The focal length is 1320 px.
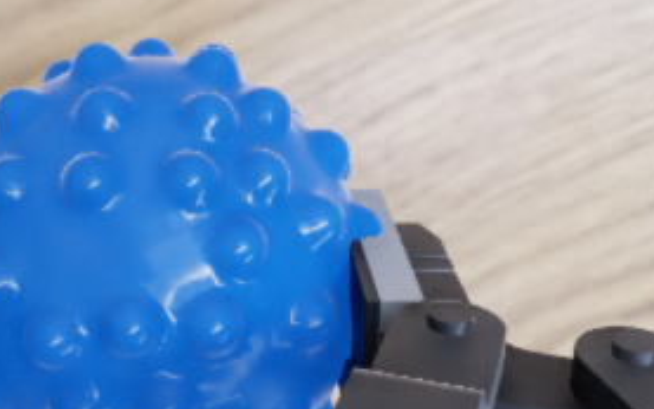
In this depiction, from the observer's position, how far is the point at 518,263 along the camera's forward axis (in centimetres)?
26.7

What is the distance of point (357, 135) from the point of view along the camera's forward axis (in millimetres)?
253

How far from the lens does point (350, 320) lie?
16.3 cm

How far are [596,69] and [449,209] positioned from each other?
0.038 meters

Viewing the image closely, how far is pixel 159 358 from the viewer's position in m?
0.148

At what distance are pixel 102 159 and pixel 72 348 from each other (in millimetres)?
22

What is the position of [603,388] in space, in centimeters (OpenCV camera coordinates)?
(2.7, 1.8, 13.6)

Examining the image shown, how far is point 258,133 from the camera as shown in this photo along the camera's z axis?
158mm

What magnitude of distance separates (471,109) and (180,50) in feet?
0.183

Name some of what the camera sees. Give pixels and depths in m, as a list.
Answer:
- blue spiky ball (175, 303): 0.148 m

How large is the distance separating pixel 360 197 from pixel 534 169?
8.7 centimetres

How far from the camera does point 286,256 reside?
0.505 feet

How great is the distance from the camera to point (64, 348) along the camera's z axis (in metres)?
0.146

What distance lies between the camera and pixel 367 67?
24.7cm

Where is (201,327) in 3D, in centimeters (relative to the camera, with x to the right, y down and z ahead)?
(-1.4, 1.4, 14.6)
